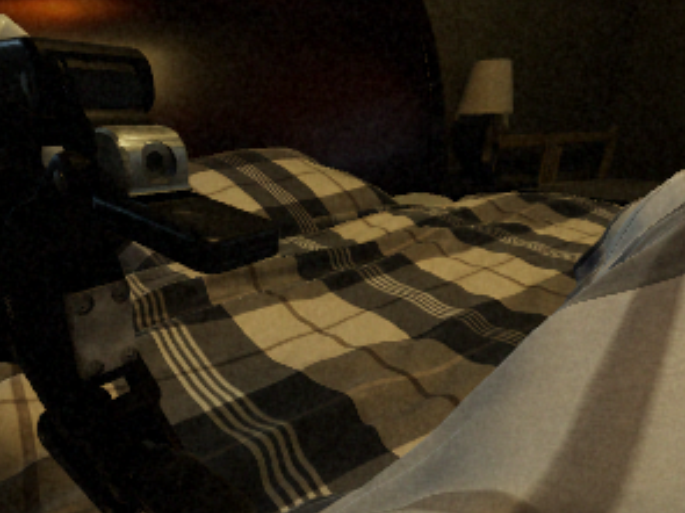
[request] Is the spot at 463,333 more remote from the camera than the spot at 549,291? (yes/no)
[reply] No
[request] Does the gap between the lens and the spot at 235,279 exceed 300 millimeters? (yes/no)
[reply] Yes
[request] Please report how much more distance separates the camera from the spot at 442,200 than from the spot at 198,435.
[reply] Approximately 1228 millimeters
[request] I'd like the distance from the camera to the spot at 124,337.
[reply] Approximately 140 millimeters
